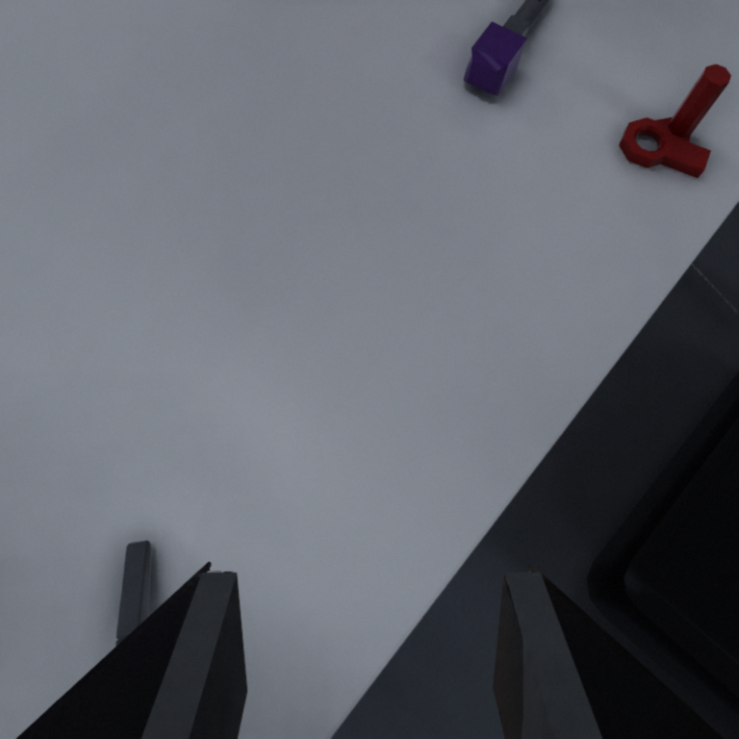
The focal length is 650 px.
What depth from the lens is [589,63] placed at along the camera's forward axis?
259 millimetres

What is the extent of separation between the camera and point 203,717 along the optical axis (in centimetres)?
9.0

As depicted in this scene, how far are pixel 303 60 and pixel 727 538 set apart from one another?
74.2cm

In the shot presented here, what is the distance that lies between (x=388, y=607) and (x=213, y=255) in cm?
12.8

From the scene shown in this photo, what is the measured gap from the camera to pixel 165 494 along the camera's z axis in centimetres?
19.7

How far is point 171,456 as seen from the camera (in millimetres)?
201

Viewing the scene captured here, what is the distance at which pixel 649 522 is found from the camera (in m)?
0.786

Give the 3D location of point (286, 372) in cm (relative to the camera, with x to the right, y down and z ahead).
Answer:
(-2.7, 0.1, 21.2)

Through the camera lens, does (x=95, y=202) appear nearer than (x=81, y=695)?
No

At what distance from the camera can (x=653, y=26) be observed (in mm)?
267

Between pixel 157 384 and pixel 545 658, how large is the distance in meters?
0.152

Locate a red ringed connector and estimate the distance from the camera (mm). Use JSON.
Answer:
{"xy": [672, 140], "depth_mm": 241}

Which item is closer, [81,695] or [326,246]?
[81,695]

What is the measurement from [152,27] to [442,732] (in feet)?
2.997

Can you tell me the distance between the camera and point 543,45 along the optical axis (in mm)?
262

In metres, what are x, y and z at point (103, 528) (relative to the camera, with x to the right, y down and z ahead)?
(-0.079, 0.047, 0.193)

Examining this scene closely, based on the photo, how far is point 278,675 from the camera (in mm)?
182

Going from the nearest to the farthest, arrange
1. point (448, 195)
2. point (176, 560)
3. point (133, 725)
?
point (133, 725) < point (176, 560) < point (448, 195)
